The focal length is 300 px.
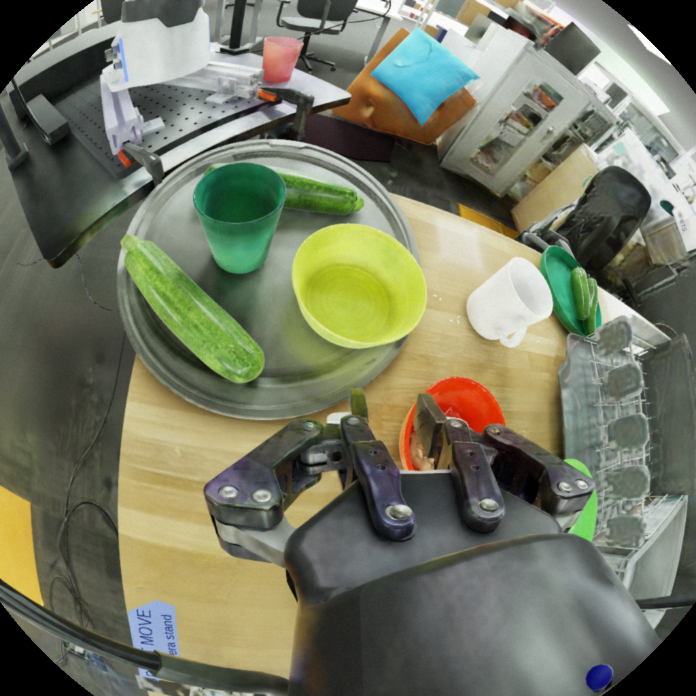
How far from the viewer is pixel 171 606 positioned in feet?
0.511

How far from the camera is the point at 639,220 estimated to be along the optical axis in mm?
614

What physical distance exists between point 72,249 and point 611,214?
4.658 ft

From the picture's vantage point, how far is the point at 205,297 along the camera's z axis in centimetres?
21.5

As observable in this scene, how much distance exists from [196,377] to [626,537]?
0.495 metres

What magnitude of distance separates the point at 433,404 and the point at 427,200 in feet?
5.524

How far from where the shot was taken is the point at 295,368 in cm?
25.6

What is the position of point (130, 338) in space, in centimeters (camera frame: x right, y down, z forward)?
(-19.0, -0.9, 21.1)

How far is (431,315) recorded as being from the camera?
0.318 meters

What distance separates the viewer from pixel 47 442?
2.142 ft

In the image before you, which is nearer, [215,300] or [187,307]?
[187,307]

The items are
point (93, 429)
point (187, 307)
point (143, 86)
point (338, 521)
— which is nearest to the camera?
point (338, 521)

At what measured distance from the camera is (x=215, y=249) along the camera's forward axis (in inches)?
8.90

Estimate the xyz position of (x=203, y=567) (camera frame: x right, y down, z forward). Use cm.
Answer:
(-12.1, 18.4, 18.1)

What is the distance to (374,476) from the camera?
8.2 centimetres

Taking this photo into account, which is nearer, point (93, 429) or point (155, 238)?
point (155, 238)

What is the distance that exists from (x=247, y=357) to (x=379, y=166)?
1.711m
